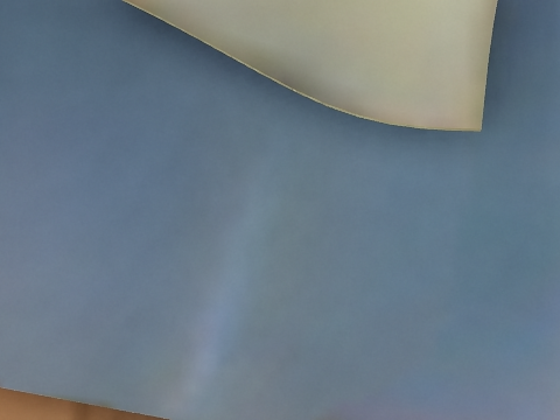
The image puts pixel (349, 247) at a depth of 8 inches.
The distance from the camera to pixel (442, 268) is 8 inches.
Straight-line distance, pixel (534, 144) to pixel (36, 169): 4 inches.
The estimated depth of pixel (534, 144) from the camera is 8 inches.
